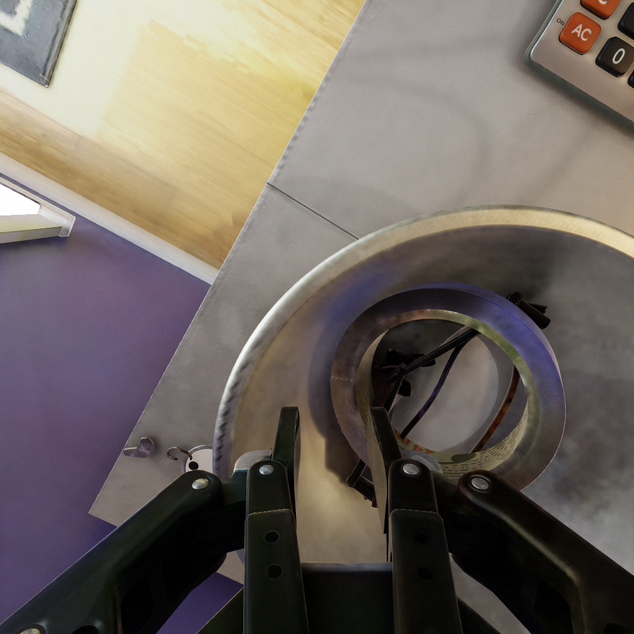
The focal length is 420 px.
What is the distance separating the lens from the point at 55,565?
248 mm

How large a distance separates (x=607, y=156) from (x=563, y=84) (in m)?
0.042

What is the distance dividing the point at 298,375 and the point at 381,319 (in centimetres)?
5.2

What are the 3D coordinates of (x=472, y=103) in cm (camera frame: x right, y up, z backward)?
(7.2, 9.8, -19.3)

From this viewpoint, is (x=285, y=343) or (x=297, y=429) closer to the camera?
(x=297, y=429)

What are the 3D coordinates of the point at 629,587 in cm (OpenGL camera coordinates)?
(6.4, -5.5, -8.6)

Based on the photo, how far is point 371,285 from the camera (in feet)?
0.636

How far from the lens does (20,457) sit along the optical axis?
11.80 inches

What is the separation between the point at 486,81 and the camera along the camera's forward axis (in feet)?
0.624

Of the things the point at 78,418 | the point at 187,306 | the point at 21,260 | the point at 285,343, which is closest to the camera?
the point at 285,343

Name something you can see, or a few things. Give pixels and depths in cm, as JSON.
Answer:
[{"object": "black sunglasses", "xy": [402, 360], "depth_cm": 21.3}]

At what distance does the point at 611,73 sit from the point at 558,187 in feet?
0.158

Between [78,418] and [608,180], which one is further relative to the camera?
[78,418]

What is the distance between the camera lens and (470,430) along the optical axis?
0.237m

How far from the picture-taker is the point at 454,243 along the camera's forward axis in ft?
0.557

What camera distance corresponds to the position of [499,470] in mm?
172

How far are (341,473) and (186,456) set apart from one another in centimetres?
9.0

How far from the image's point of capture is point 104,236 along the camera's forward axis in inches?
32.05
